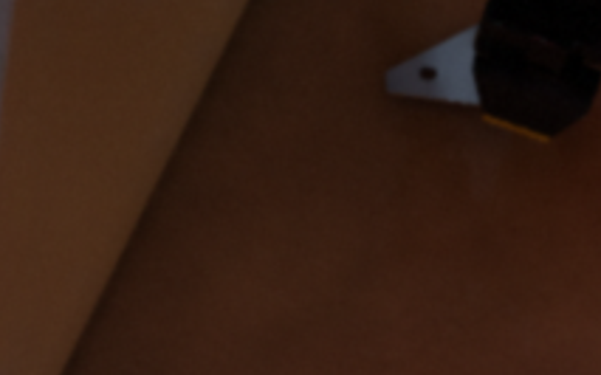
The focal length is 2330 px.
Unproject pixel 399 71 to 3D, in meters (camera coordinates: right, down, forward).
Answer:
(0.051, -0.060, 1.211)

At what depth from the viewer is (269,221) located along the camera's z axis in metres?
1.164

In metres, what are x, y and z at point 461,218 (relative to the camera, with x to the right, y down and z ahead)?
(0.080, 0.015, 1.158)

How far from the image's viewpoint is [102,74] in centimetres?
87.8

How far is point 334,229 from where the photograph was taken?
1.158 meters

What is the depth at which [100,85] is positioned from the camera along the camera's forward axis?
88.1 cm

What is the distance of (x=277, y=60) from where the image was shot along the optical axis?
1230 millimetres

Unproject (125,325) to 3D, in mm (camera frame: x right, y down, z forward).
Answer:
(-85, 67, 1129)

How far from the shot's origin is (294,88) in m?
1.217

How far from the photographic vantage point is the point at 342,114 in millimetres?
1205

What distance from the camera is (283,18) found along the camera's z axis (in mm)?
1248

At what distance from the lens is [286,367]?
110.8cm
